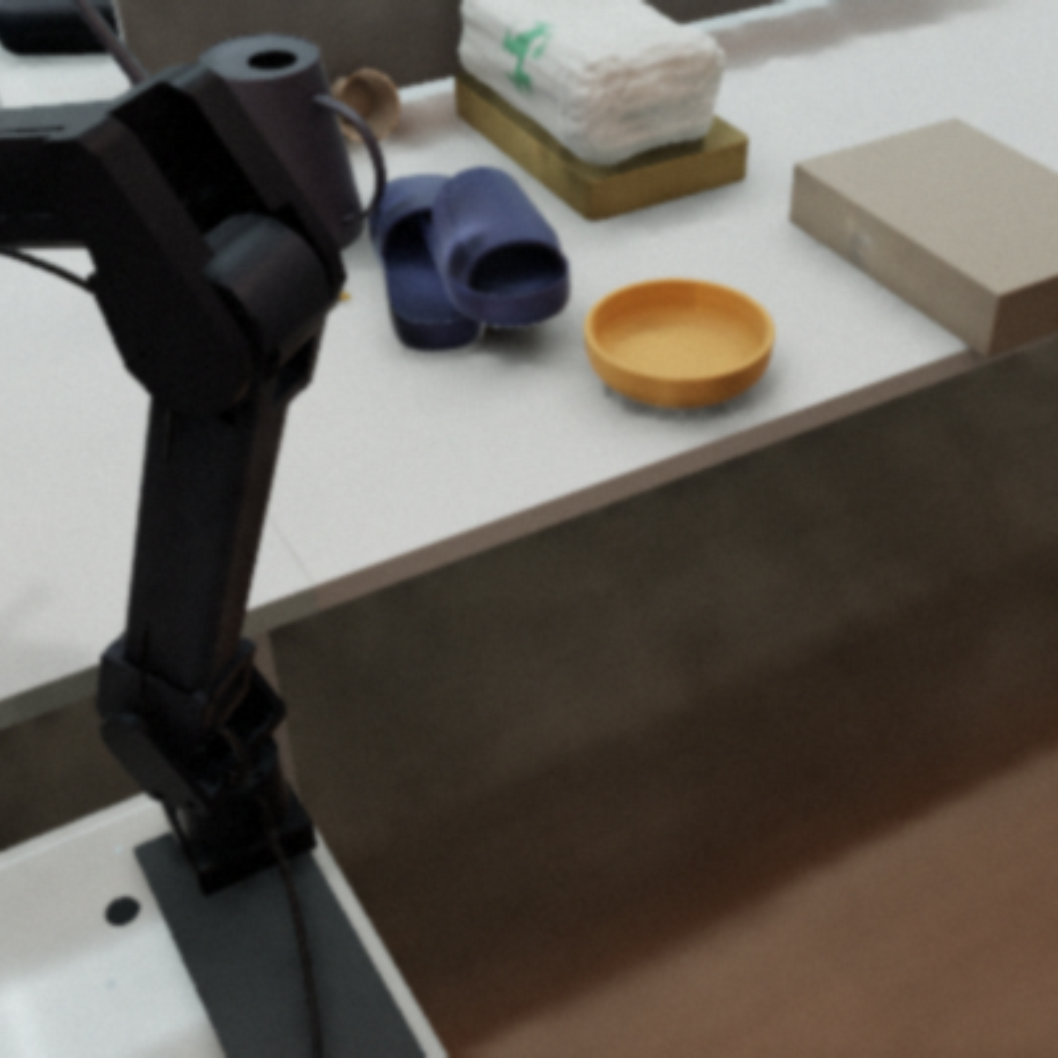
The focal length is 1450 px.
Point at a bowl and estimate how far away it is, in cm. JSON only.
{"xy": [641, 334], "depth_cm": 123.8}
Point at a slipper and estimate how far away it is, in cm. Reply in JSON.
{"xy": [506, 276], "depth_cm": 122.3}
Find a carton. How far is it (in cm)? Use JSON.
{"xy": [1032, 268], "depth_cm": 121.4}
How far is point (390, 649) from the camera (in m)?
2.015
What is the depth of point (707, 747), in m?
1.877
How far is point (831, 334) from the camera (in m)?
1.252
